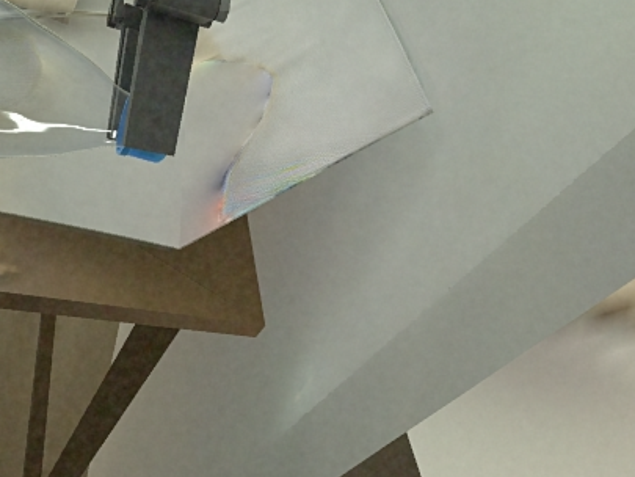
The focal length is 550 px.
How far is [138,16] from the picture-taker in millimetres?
275

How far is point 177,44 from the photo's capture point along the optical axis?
0.775ft

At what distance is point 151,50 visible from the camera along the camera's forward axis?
0.232 m

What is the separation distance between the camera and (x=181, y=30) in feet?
0.771

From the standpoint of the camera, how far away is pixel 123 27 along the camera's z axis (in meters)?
0.276

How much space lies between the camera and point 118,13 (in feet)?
0.891

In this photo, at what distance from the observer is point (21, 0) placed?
17.74 inches

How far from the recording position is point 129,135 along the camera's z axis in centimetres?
23.8

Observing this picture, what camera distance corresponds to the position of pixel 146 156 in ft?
0.864
